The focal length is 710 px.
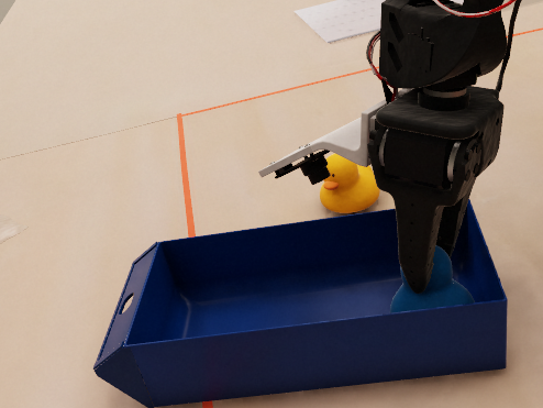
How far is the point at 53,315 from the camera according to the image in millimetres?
488

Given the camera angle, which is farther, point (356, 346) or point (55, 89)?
point (55, 89)

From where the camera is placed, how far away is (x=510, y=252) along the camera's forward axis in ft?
1.472

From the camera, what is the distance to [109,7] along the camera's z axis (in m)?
1.304

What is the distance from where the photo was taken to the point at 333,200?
0.523 m

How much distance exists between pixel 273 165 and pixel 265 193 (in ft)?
0.647

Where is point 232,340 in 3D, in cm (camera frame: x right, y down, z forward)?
(-2.0, 6.9, 36.0)

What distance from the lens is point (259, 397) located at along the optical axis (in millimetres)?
382

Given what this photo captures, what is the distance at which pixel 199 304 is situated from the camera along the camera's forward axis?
0.461 metres

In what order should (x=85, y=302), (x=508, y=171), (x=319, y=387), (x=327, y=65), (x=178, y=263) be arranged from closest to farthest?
(x=319, y=387), (x=178, y=263), (x=85, y=302), (x=508, y=171), (x=327, y=65)

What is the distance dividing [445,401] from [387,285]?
3.95 inches

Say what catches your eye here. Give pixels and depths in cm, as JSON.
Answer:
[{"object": "white paper sheet", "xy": [332, 17], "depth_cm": 96.9}, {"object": "blue box", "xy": [281, 291], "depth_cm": 45.4}]

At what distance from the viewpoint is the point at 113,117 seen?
804 millimetres

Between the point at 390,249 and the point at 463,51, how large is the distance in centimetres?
17.2

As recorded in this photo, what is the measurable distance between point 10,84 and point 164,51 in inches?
8.64

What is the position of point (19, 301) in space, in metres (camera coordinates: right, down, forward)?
(-0.182, 0.070, 0.511)

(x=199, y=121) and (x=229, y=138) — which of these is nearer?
(x=229, y=138)

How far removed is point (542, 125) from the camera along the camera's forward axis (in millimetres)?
587
